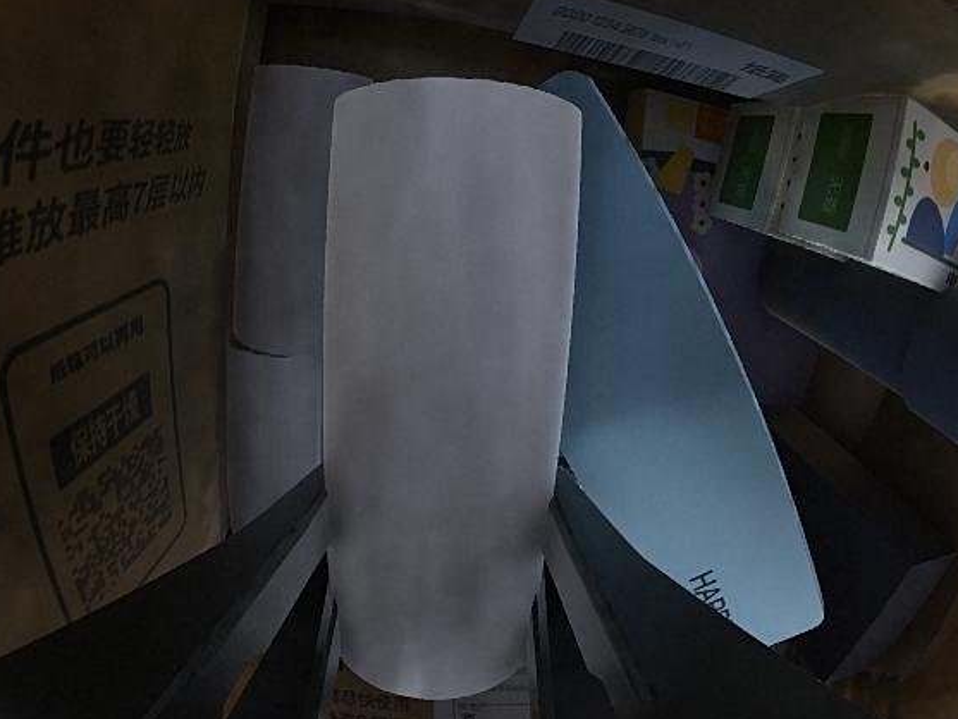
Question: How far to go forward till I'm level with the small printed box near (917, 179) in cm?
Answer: 3.8

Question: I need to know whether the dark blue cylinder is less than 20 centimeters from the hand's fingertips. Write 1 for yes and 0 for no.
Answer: 1

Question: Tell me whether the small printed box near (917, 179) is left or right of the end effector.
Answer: right

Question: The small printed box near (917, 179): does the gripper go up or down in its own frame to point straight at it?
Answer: up

